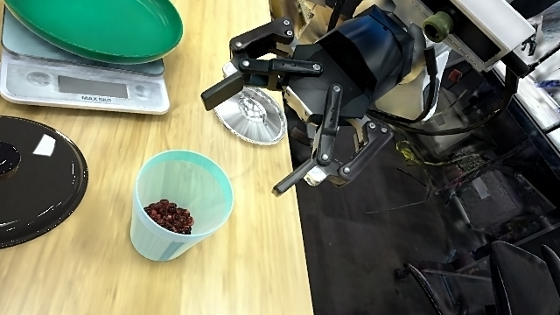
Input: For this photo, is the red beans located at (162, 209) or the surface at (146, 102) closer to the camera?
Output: The red beans located at (162, 209)
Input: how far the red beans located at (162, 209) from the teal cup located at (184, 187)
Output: 2.8 centimeters
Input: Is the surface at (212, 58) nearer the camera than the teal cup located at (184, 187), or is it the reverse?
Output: The teal cup located at (184, 187)
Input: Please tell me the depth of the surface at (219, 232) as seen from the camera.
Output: 31.7 centimeters
